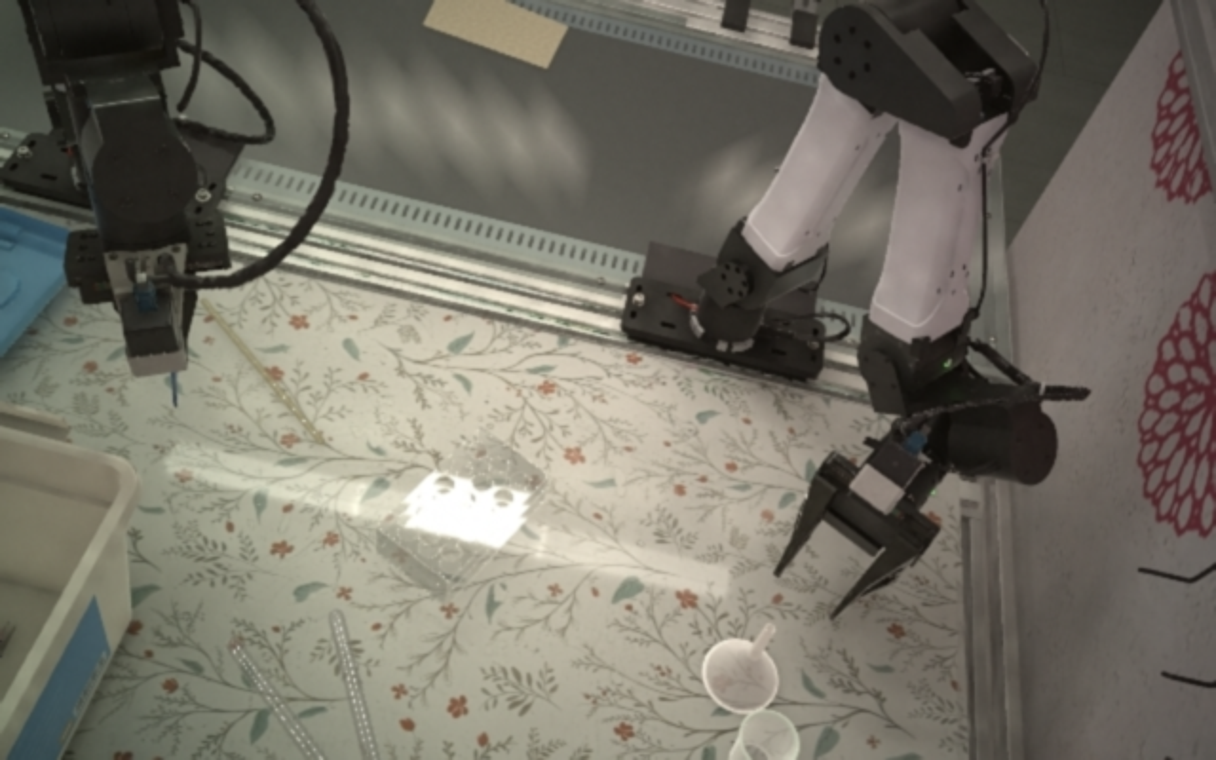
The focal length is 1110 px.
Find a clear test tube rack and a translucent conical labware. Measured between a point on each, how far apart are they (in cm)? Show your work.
Clear test tube rack: pixel (453, 498), depth ≈ 89.3 cm
Translucent conical labware: pixel (730, 675), depth ≈ 86.1 cm
Offset across the image ≈ 25.7 cm
Depth offset = 89.3 - 86.1 = 3.2 cm
Distance = √(offset across the image² + depth offset²) = √(25.7² + 3.2²) = 25.9 cm
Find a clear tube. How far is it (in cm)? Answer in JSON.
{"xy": [274, 702], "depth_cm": 80.5}
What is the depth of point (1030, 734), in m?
0.940
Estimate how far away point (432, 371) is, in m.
1.021
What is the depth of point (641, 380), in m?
1.052
